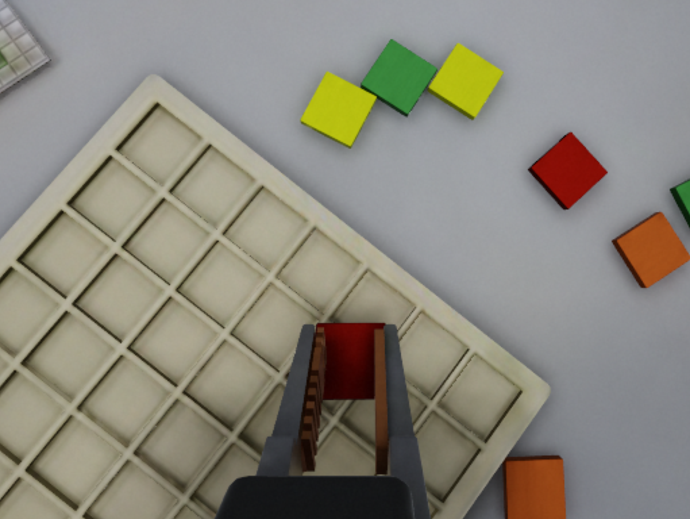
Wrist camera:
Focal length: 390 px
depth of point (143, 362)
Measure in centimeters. 16.4
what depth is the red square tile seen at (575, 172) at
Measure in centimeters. 16.6
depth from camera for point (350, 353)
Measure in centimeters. 13.8
